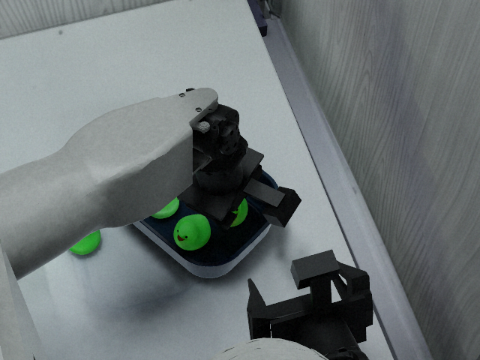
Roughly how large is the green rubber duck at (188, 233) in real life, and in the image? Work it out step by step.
Real size: about 5.0 cm
Endpoints: (174, 237), (210, 228)
Apparent size = sqrt((210 - 174)^2 + (237 - 228)^2) = 37 px
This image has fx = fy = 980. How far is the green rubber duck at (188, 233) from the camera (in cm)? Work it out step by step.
Depth = focal length * real size / apparent size = 980 * 5.0 / 37 = 132.4 cm
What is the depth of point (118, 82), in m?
1.443
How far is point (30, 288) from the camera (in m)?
1.271
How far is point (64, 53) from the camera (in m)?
1.468
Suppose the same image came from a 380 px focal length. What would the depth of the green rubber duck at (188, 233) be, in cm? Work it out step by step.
Depth = focal length * real size / apparent size = 380 * 5.0 / 37 = 51.4 cm
